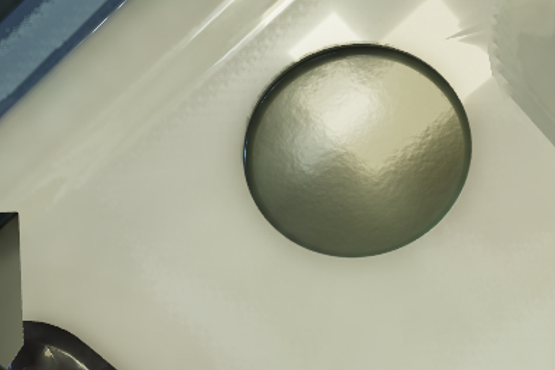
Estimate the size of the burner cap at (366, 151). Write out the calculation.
True span ≈ 6.5 cm
Edges: (243, 151), (471, 151)
Span in the image = 471 - 243 = 228 px
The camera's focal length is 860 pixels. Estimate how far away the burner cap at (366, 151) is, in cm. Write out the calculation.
Depth = focal length * true span / span in the image = 860 * 6.5 / 228 = 24.5 cm
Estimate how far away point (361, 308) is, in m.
0.268
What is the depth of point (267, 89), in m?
0.242
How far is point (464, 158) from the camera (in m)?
0.248
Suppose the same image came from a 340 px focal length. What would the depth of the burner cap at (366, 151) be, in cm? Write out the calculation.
Depth = focal length * true span / span in the image = 340 * 6.5 / 228 = 9.7 cm
